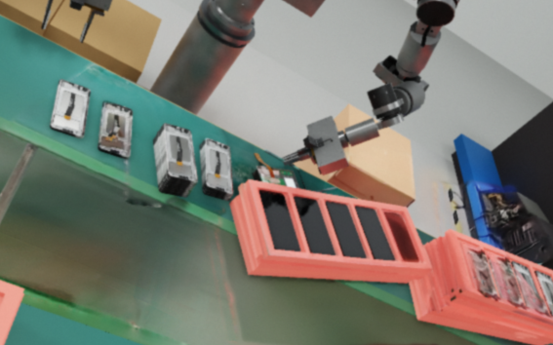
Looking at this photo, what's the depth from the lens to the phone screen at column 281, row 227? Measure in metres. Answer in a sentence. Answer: I'd say 1.39 m.
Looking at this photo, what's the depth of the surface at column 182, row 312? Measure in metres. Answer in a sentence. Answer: I'd say 1.21 m.
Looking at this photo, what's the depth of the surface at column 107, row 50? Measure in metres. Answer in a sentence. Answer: I'd say 2.14 m.
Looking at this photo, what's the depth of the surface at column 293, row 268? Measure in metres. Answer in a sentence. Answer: I'd say 1.39 m.
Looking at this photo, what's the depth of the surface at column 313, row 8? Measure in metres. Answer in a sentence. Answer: I'd say 1.49 m.
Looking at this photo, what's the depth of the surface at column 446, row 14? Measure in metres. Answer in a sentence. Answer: I'd say 1.50 m.
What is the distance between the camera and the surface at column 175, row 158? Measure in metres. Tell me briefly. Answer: 1.38 m or so.
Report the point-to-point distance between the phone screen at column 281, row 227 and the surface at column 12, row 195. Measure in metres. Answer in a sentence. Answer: I'd say 0.58 m.
